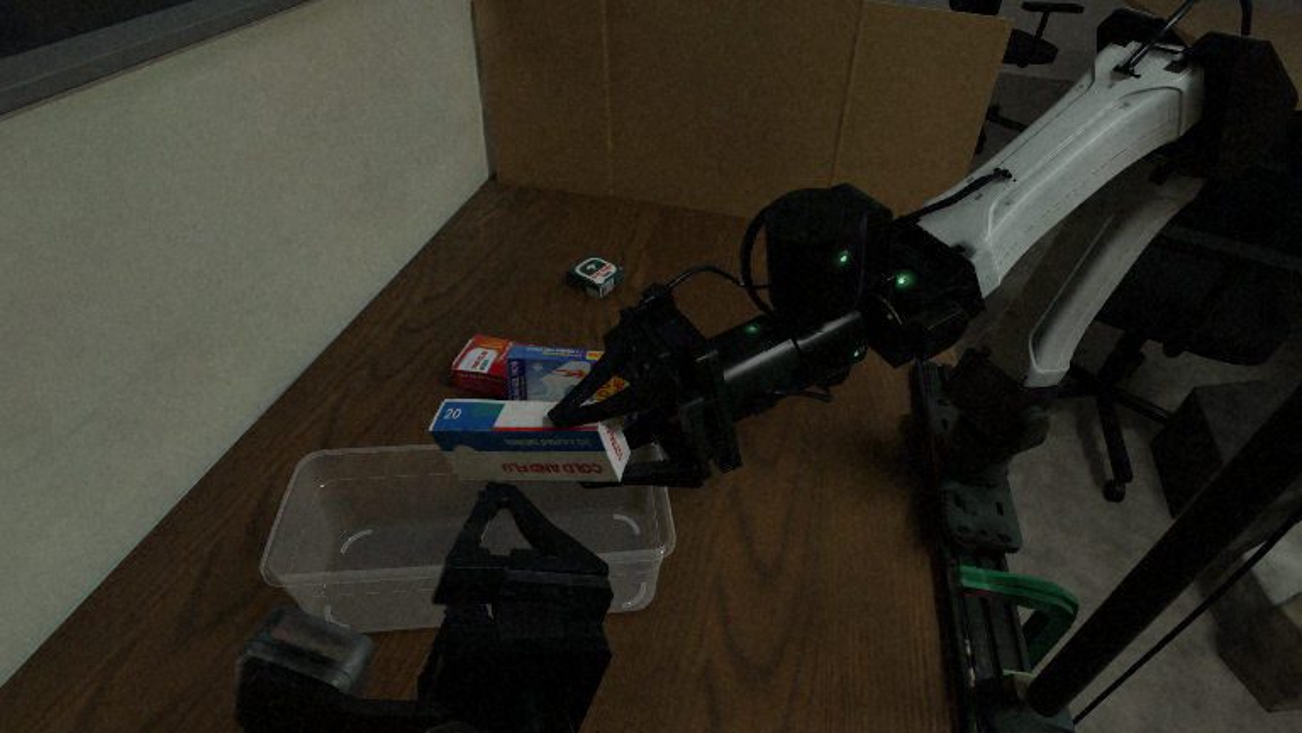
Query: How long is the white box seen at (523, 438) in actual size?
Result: 12.3 cm.
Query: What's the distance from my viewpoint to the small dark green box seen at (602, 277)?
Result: 96.6 cm.
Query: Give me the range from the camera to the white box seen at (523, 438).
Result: 41.3 cm.
